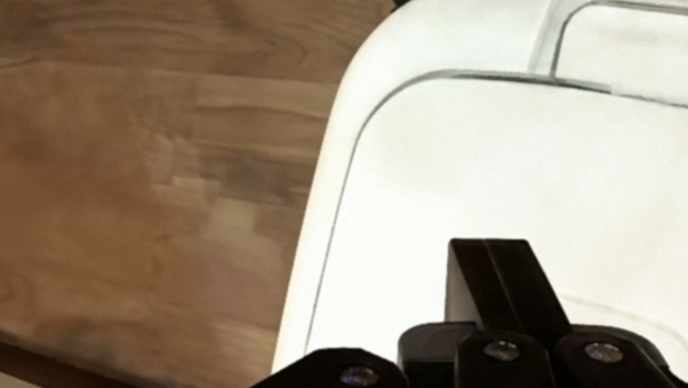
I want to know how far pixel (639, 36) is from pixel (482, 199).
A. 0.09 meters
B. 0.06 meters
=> A.
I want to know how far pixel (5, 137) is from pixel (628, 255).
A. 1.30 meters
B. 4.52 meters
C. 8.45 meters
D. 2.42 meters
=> A.
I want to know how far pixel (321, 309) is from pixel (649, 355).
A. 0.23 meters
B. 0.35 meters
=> B.
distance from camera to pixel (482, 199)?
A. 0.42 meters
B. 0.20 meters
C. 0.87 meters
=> A.
